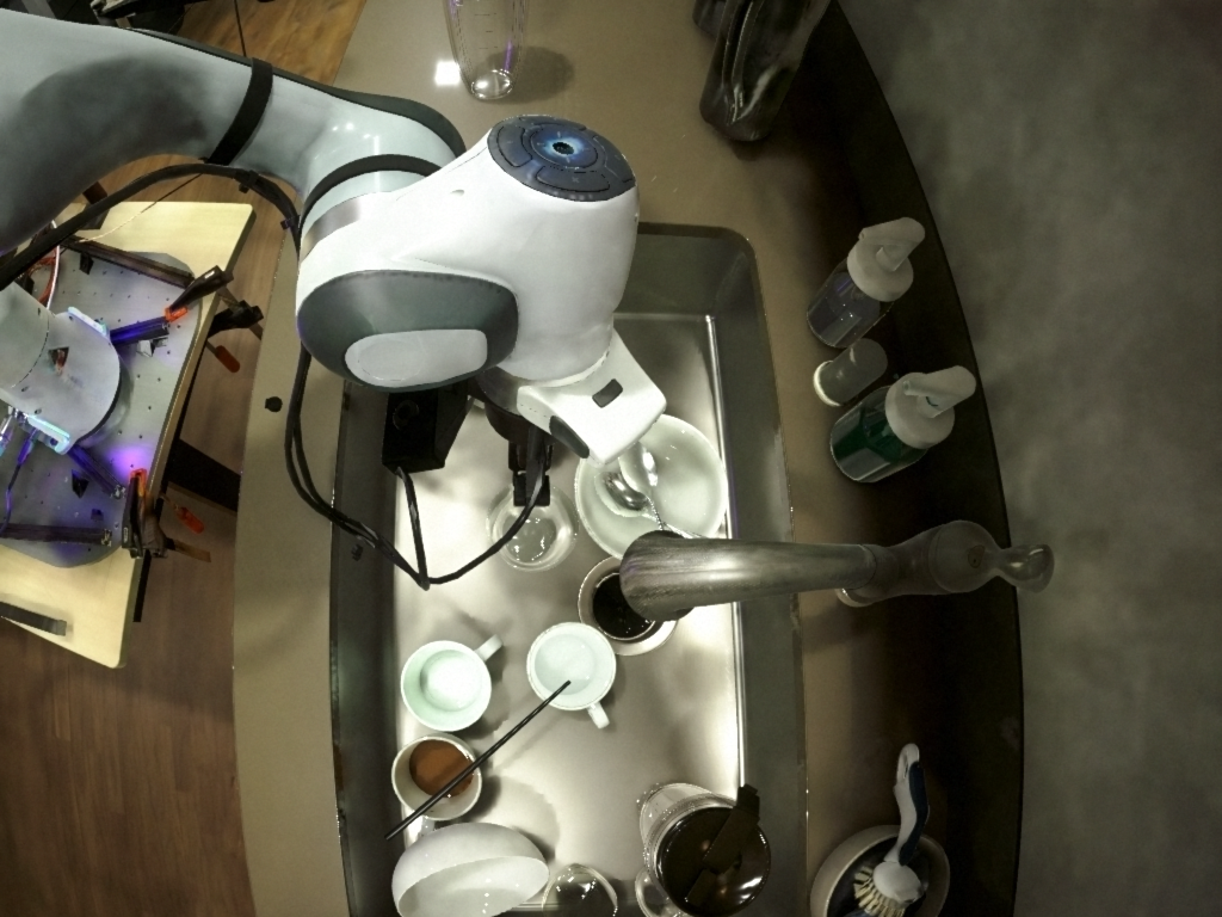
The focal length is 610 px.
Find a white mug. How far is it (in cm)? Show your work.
Position in the image: (586, 671)
Edge pixels: (531, 647), (611, 685)
Size in the image = sqrt((611 - 531)**2 + (685 - 647)**2) = 89 px
Real size ~ 8.9 cm
Distance from the camera = focal length * real size / size in the image = 610 * 8.9 / 89 = 61.0 cm
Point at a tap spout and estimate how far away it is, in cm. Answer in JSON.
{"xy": [659, 557], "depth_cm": 32.6}
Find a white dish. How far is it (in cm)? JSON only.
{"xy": [486, 873], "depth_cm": 55.4}
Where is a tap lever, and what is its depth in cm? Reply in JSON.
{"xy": [966, 564], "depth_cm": 33.5}
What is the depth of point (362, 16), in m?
0.65
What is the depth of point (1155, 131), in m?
0.24
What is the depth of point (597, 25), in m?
0.68
